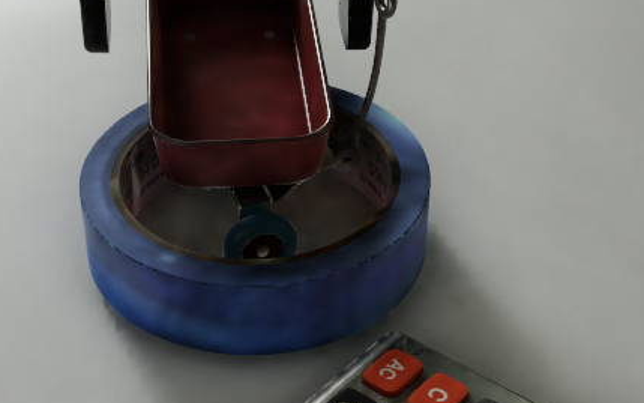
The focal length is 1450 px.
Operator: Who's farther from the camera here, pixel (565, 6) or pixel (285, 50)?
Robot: Pixel (565, 6)
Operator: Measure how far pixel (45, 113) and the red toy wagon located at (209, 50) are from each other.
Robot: Approx. 6.1 cm
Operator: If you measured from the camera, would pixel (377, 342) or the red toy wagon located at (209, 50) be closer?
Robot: Pixel (377, 342)
